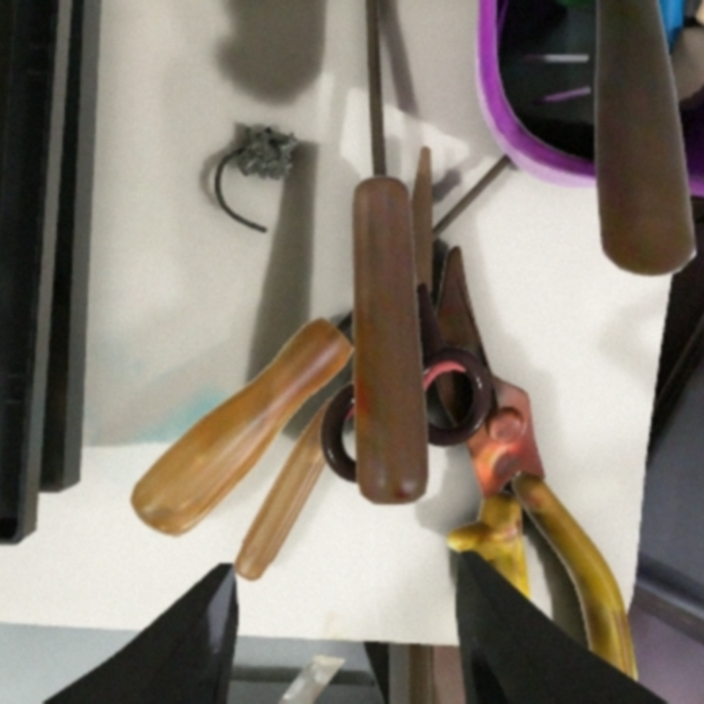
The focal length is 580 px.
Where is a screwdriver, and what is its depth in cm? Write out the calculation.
Location: (386, 239)
Endpoints: (352, 252), (414, 251)
Apparent size = sqrt((414 - 352)^2 + (252 - 251)^2) = 62 px
Real size: about 2.3 cm
Depth = focal length * real size / apparent size = 580 * 2.3 / 62 = 21.5 cm
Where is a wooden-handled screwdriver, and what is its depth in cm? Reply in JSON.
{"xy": [288, 497], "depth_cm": 22.6}
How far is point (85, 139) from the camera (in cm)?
19.3
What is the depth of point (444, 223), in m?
0.24
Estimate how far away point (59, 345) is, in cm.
18.7
